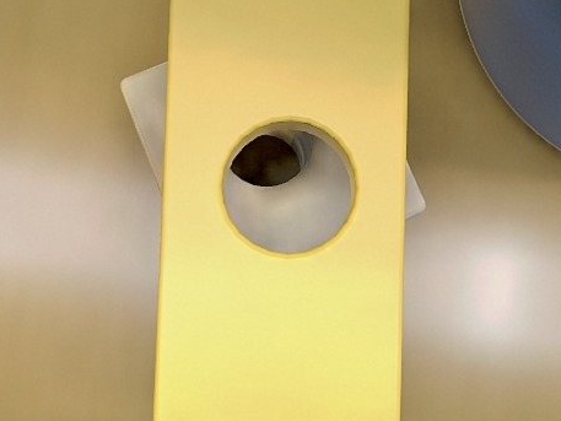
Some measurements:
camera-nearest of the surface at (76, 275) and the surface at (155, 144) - The surface at (155, 144).
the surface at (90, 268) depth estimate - 138 mm.
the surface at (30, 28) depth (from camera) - 141 mm.
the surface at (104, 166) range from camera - 139 mm.
